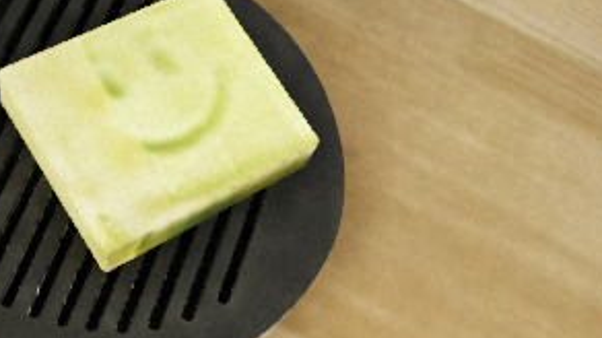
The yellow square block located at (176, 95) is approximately 61 millimetres in width.
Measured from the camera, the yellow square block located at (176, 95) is 194 millimetres away.
